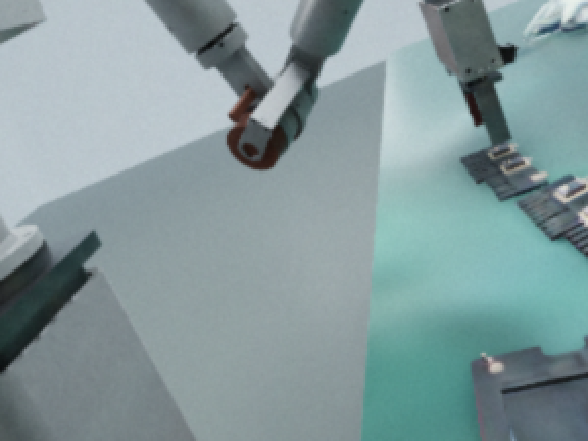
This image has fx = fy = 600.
* **d(pixel (203, 41), the finished heat sink at pixel (584, 207)):** 46 cm
* **the finished heat sink at pixel (584, 207) depth (from camera):** 53 cm
* **pixel (119, 423) distance from pixel (3, 280):** 13 cm
* **distance camera to pixel (35, 21):** 46 cm
* **closer to camera (pixel (3, 280) vs pixel (203, 41)):** Pixel (3, 280)
* **distance camera to pixel (60, 360):** 40 cm
